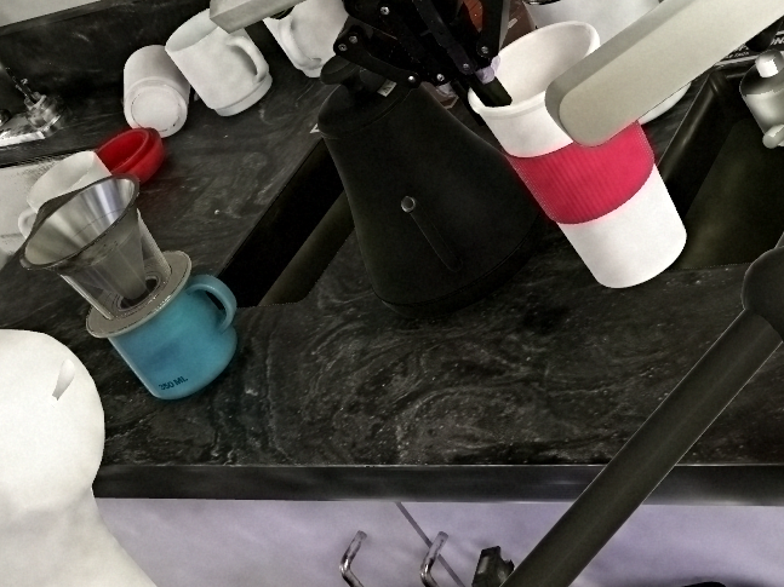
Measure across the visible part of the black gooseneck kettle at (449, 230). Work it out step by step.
Physical size ≈ 15.7 cm
Endpoints: (390, 109), (482, 298)
Size in pixels = √((482 − 390)² + (298 − 109)²) = 210 px
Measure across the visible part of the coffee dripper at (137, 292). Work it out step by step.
Physical size ≈ 5.9 cm
Endpoints: (109, 254), (154, 315)
Size in pixels = √((154 − 109)² + (315 − 254)²) = 76 px
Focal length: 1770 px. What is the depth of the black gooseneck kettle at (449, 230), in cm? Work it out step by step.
Distance from the camera = focal length × physical size / size in pixels = 1770 × 15.7 / 210 = 132.3 cm
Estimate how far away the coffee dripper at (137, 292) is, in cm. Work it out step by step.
Distance from the camera = focal length × physical size / size in pixels = 1770 × 5.9 / 76 = 137.4 cm
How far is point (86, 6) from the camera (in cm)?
202.3
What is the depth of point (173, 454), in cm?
137.6
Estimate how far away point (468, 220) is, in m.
1.298
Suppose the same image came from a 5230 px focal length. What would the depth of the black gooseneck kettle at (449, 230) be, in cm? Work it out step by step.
Distance from the camera = focal length × physical size / size in pixels = 5230 × 15.7 / 210 = 391.0 cm
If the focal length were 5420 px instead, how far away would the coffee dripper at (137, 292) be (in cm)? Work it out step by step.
Distance from the camera = focal length × physical size / size in pixels = 5420 × 5.9 / 76 = 420.8 cm
